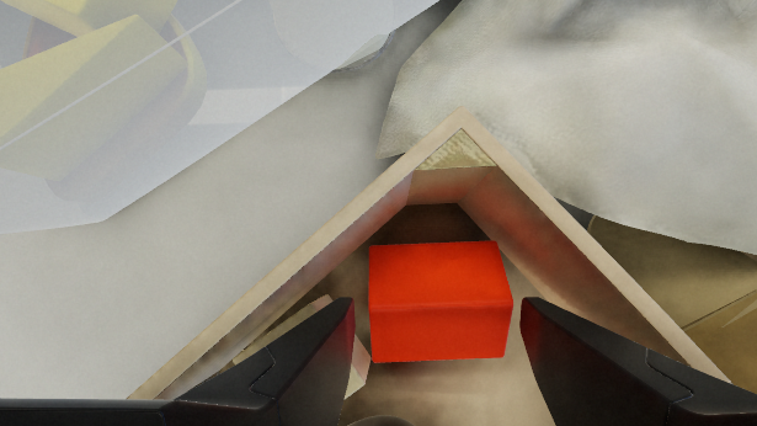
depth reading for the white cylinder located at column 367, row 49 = 149 millimeters
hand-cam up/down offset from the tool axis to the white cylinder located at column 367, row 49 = Up by 78 millimeters
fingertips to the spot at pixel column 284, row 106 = Left by 57 millimeters / up by 57 millimeters / forward by 62 millimeters
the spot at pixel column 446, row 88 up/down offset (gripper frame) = Up by 62 millimeters
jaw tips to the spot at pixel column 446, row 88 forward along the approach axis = 34 millimeters
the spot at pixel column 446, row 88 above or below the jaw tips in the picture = Above
